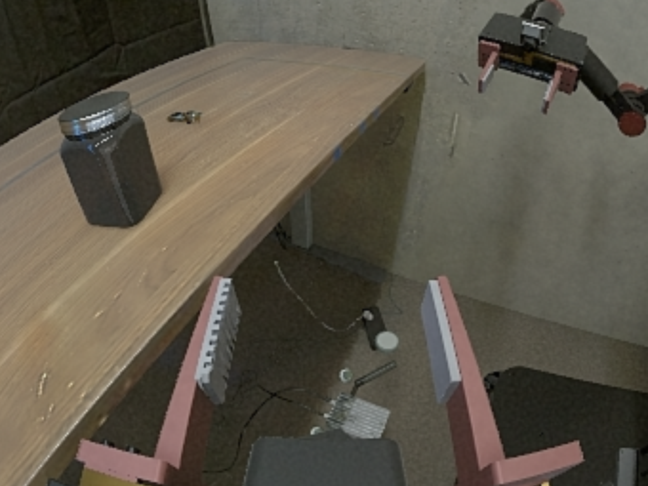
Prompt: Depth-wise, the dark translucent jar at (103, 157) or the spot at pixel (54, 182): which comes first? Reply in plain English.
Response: That's the dark translucent jar at (103, 157).

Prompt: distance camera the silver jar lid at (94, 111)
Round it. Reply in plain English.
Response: The depth is 29 centimetres.

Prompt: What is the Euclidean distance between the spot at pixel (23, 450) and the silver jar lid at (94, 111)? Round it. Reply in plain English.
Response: I get 30 centimetres.

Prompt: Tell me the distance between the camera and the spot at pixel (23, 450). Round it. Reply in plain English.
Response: I'd say 17 centimetres.

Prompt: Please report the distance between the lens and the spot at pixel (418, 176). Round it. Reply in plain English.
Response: It's 116 centimetres away.

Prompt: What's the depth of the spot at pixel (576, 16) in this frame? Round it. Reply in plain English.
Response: Around 63 centimetres.

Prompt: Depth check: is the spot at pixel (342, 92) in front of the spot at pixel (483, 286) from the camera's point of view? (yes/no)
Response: Yes

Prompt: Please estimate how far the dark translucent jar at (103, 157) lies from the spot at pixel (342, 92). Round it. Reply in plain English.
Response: Straight line: 49 centimetres.

